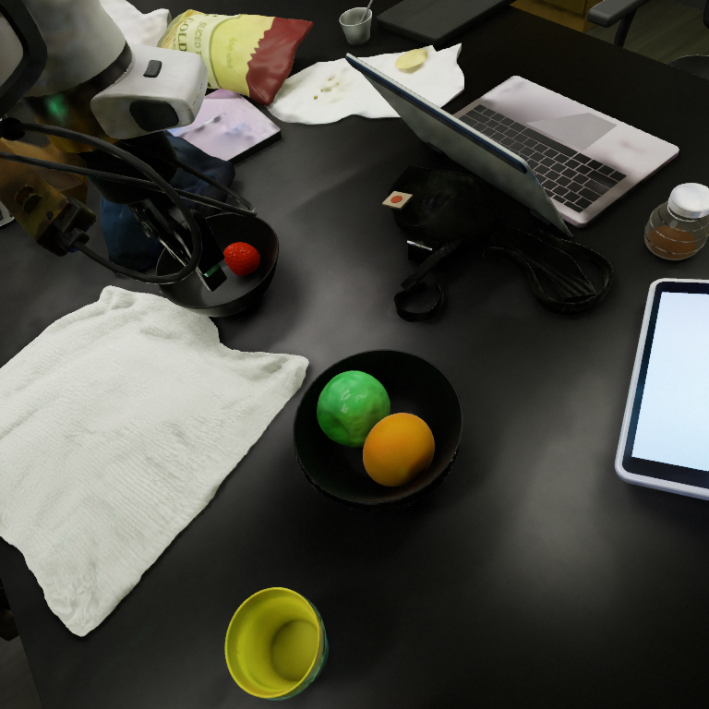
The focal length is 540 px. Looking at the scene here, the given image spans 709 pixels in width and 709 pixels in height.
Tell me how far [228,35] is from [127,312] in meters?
0.574

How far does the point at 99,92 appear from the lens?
0.373m

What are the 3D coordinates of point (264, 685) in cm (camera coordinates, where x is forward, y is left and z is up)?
(43.9, 7.3, -26.9)

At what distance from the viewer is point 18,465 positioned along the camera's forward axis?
25.67 inches

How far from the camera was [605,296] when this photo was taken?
67.6 centimetres

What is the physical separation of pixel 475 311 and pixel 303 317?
0.750 ft

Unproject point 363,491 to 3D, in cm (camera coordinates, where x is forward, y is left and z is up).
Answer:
(54.0, -0.9, -13.7)

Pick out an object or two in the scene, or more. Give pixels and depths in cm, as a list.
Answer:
- white towel [176,421]: 66.1 cm
- orange ball [387,445]: 50.3 cm
- silver laptop [500,127]: 86.3 cm
- black pouch [419,206]: 79.2 cm
- green ball [348,426]: 54.0 cm
- yellow cup [266,654]: 49.0 cm

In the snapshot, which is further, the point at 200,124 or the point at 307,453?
the point at 200,124

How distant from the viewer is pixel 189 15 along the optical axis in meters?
1.117

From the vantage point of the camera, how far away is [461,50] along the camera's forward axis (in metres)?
1.023

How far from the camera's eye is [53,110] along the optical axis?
1.223 ft

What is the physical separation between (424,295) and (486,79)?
1.633 ft

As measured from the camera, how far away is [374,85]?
75.4 cm

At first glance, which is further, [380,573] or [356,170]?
[356,170]

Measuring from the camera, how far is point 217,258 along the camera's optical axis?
1.630 ft

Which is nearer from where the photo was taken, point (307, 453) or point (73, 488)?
point (307, 453)

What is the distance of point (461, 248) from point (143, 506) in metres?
0.522
